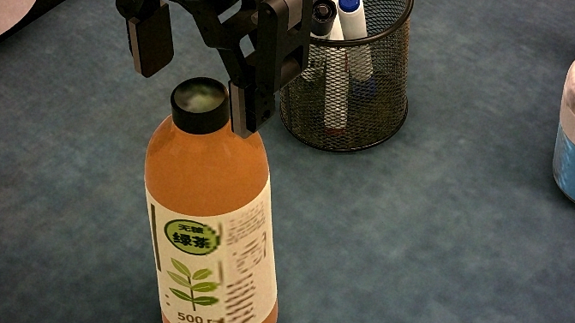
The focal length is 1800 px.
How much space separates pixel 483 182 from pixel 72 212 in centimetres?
25.7

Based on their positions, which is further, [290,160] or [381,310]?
[290,160]

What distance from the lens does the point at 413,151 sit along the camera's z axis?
1148mm

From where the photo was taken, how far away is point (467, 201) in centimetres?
111.5

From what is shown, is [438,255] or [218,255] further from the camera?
[438,255]

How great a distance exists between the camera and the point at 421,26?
4.044ft

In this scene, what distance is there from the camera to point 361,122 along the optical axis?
1.131 metres

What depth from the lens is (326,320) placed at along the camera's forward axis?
3.452ft

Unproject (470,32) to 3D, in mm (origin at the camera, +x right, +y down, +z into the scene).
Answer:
(124, -88, 1227)

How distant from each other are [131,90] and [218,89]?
285mm

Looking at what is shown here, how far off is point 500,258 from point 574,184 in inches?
2.60

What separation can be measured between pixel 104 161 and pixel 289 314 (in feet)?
0.576

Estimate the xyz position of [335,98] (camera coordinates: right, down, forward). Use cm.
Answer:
(3.0, -4.0, 113.7)

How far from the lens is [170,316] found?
3.311 feet

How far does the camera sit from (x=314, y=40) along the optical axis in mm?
1080

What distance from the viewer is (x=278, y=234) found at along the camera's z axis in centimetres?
110.1
